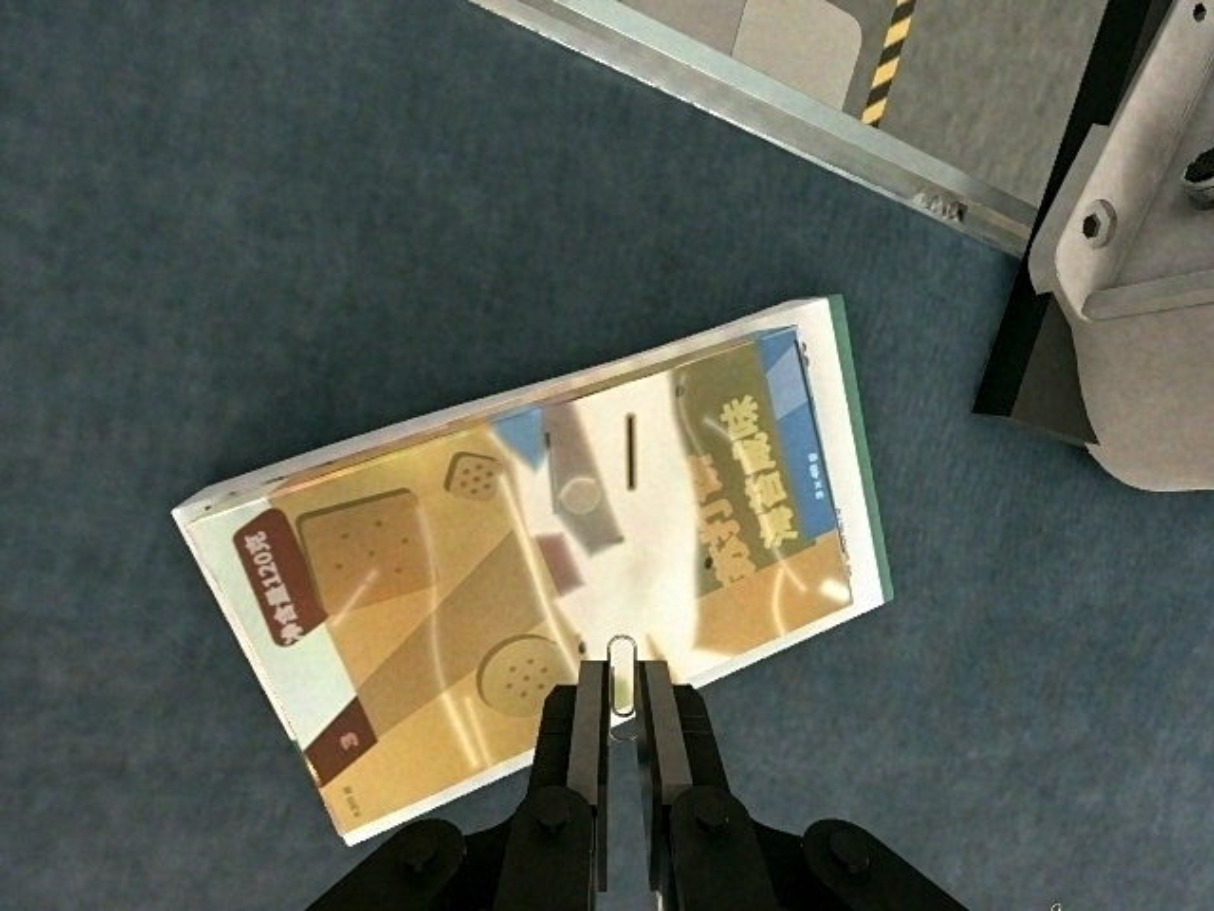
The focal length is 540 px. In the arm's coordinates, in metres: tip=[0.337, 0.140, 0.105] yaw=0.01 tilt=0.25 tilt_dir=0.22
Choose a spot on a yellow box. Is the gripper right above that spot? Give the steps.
Yellow box: pixel (410, 583)
Spot straight below the gripper: (594, 647)
Error right in the image ≈ -0.046 m
Error up in the image ≈ 0.023 m
Image right, in the arm's axes = (cos(yaw), sin(yaw)) = (cos(0.01), sin(0.01)) = (1.000, 0.010)
Image up, in the arm's axes = (-sin(yaw), cos(yaw)) = (-0.010, 1.000)
Move = error right × image right + error up × image up = -0.046 × (1.000, 0.010) + 0.023 × (-0.010, 1.000) = (-0.046, 0.023) m
Goal = tip + move = (0.337, 0.140) + (-0.046, 0.023) = (0.291, 0.163) m
Length of the move = √((-0.046)² + 0.023²) = 0.051 m
Lined up (within 0.02 m)? 0.051 ≥ 0.02, so no
